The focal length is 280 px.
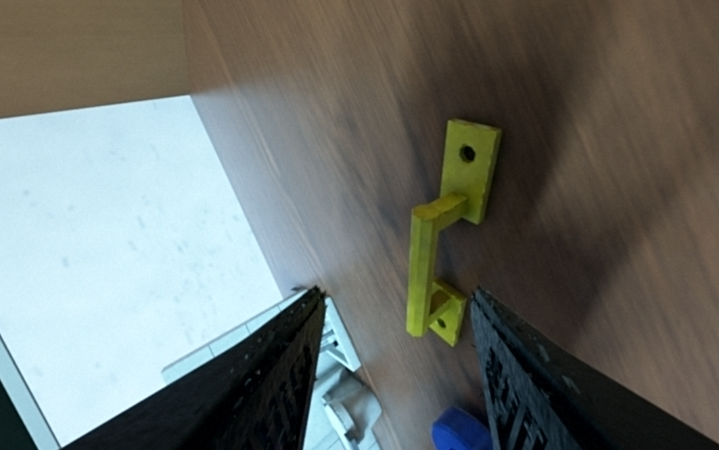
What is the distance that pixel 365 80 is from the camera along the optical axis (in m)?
0.15

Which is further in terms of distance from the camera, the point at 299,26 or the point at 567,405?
the point at 299,26

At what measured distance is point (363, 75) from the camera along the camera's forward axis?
0.15 metres

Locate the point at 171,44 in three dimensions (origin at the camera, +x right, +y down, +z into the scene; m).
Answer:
(-0.297, -0.293, 0.458)

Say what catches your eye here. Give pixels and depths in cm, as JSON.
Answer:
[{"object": "grab rail", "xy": [458, 183], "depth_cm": 12.1}]

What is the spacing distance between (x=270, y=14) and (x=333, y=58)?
0.09 m

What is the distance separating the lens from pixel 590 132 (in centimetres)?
7.9

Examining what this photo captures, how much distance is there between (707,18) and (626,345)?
0.329 feet

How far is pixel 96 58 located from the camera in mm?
437

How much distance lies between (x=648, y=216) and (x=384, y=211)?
13.1cm

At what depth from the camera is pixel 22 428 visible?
2.137ft

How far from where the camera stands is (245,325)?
40.5 centimetres

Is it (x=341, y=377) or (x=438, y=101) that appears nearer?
(x=438, y=101)

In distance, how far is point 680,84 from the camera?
0.197 ft

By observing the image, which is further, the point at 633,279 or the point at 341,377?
the point at 341,377

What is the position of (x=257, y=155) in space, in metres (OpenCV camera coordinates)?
(-0.133, -0.095, 0.382)

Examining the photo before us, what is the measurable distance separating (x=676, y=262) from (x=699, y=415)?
0.06 metres

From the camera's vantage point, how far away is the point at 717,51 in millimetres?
54
